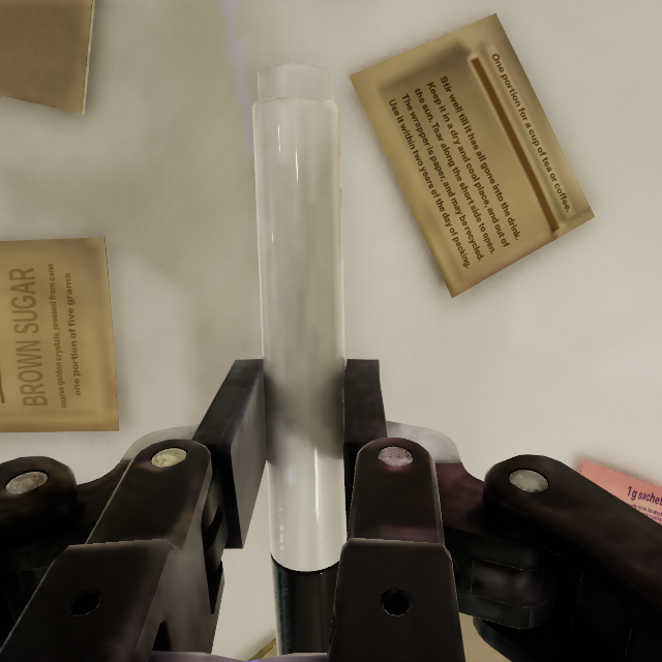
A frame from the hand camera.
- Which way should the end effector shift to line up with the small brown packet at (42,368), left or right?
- Left
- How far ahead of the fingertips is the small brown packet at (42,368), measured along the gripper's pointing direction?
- 4.4 cm
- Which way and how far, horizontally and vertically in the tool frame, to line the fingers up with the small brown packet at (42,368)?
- Left by 9.0 cm, down by 1.3 cm
